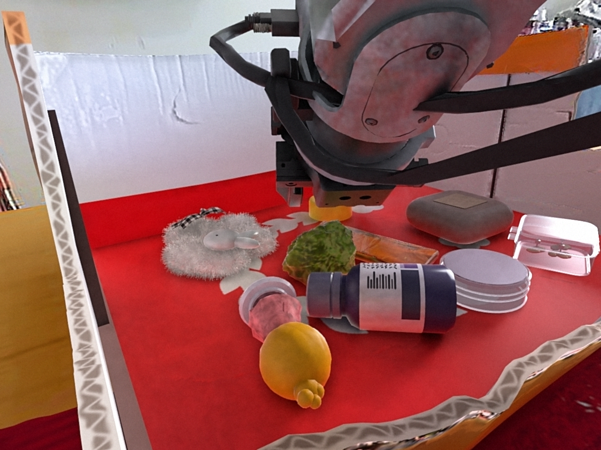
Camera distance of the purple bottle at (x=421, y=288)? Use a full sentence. Along the camera's viewing axis, the purple bottle at (x=421, y=288) is 145mm out.
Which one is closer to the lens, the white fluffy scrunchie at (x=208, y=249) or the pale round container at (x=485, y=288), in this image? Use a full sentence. Between the white fluffy scrunchie at (x=208, y=249) and the pale round container at (x=485, y=288), the one that comes first in depth is the pale round container.
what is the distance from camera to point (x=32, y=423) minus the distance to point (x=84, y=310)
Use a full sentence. Point (x=32, y=423) is more remote from the camera than point (x=84, y=310) by 31mm.
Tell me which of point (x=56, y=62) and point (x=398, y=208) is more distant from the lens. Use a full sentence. Of point (x=56, y=62) and point (x=398, y=208), the more remote from the camera is point (x=398, y=208).
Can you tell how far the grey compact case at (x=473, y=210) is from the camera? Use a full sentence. From the look of it, the grey compact case at (x=473, y=210) is 229mm from the camera.
